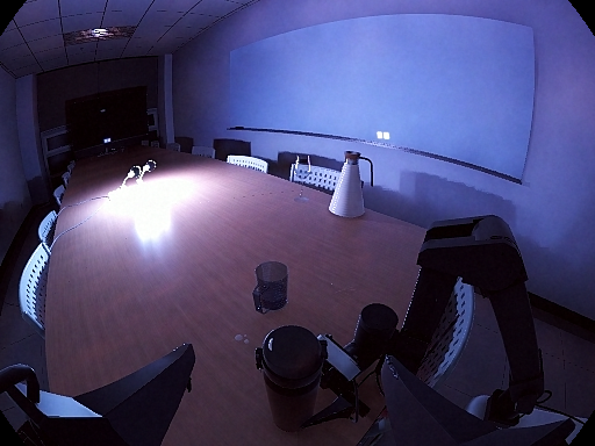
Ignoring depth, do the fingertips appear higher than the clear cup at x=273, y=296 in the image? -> No.
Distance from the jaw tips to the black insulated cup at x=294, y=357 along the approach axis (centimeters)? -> 9.1cm in the pointing direction.
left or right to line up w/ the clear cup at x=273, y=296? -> I'd say left.
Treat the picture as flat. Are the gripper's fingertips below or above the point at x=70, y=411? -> The gripper's fingertips appear above the point at x=70, y=411 in the picture.
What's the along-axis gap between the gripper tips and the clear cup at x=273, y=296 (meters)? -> Approximately 0.387m.
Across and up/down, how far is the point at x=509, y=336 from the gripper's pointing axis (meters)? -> The in-plane displacement from the gripper axis to the point at x=509, y=336 amounts to 0.267m to the right and 0.100m down.
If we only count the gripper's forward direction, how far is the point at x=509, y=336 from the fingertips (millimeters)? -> That'd be 94mm.
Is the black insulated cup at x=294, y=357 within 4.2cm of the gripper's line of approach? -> No
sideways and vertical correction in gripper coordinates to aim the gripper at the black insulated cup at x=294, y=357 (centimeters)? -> You'd move 0.1cm to the left and 8.3cm down.
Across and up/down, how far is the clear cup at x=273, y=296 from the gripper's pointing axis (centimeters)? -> The gripper should go 6.2cm to the left and 18.9cm down.
